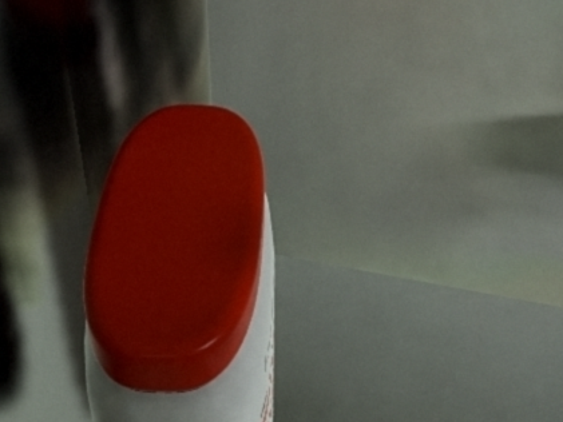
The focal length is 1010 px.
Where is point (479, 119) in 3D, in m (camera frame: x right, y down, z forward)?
(0.047, -0.022, 0.239)

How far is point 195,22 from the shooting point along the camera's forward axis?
0.548 feet

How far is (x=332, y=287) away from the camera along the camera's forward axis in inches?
11.01

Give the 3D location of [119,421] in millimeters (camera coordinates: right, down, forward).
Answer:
(-19, 25, 120)

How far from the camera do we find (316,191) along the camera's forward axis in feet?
0.879

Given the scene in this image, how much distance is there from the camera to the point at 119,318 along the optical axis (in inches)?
4.54

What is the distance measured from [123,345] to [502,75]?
142mm

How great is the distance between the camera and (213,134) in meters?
0.139

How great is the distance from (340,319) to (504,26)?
0.093 metres

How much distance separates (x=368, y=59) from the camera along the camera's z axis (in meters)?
0.235

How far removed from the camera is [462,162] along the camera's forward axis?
24.9 cm

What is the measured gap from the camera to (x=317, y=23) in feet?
0.759

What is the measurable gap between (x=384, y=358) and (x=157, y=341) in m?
0.156
